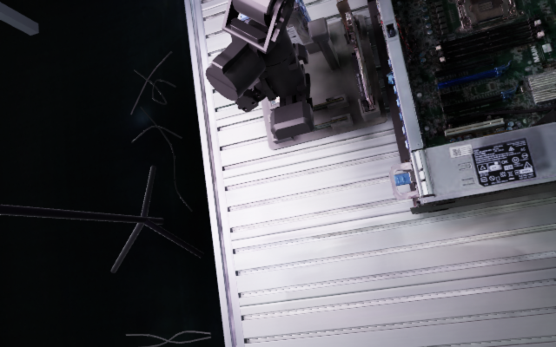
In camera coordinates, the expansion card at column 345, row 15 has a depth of 73.2 cm.
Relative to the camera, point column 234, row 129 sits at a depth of 85.7 cm.
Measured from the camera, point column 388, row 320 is 72.2 cm away.
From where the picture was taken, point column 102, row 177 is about 194.4 cm away.
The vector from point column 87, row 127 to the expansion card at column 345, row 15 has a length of 161.1 cm.
